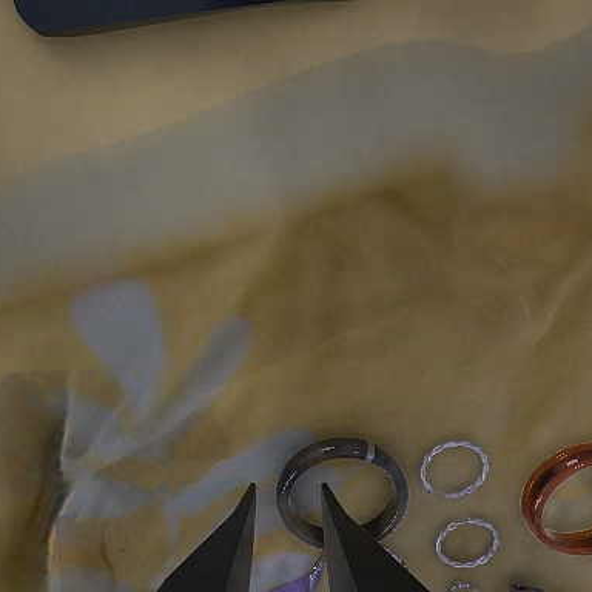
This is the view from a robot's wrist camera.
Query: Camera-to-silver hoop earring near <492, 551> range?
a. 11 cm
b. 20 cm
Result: b. 20 cm
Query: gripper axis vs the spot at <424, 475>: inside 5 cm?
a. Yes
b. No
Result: b. No
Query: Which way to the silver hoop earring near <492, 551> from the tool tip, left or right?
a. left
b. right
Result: b. right
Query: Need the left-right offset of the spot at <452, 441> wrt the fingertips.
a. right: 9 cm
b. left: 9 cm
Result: a. right: 9 cm
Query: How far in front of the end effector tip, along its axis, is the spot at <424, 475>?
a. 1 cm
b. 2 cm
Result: b. 2 cm
